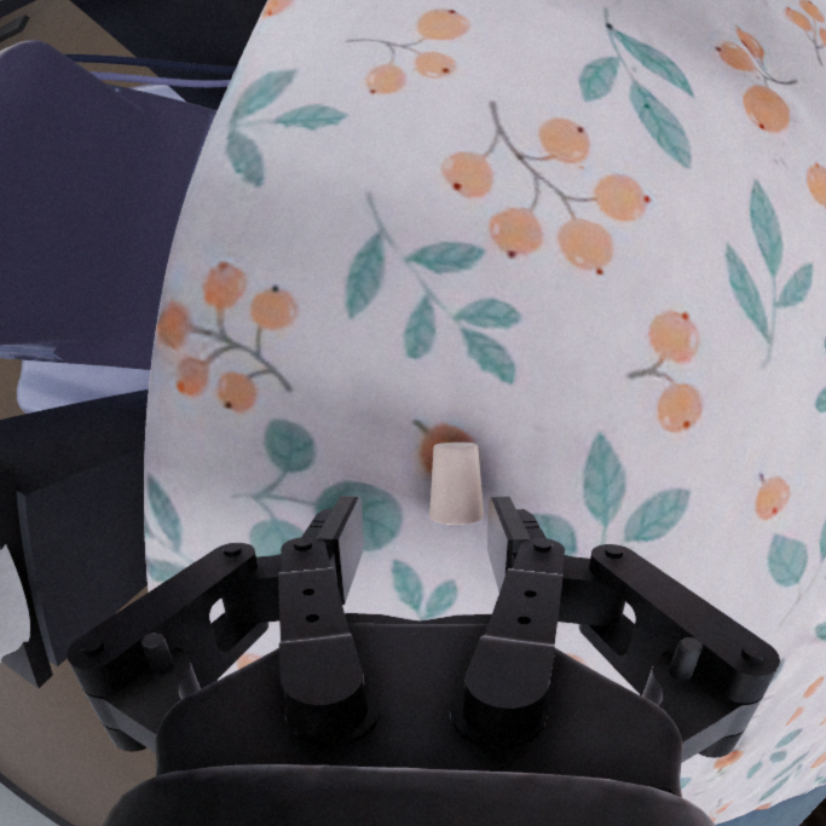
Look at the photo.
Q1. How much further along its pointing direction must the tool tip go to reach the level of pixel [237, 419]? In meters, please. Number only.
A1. 0.026

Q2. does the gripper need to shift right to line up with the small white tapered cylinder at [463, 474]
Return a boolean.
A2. True

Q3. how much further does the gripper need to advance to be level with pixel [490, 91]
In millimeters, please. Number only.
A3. 27

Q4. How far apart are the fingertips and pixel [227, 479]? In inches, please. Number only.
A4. 3.5

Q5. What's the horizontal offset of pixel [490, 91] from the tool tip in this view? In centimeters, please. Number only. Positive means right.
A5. 2.6

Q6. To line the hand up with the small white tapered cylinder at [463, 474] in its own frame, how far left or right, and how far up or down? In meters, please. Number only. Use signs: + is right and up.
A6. (0.014, 0.017)

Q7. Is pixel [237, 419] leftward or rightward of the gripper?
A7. left

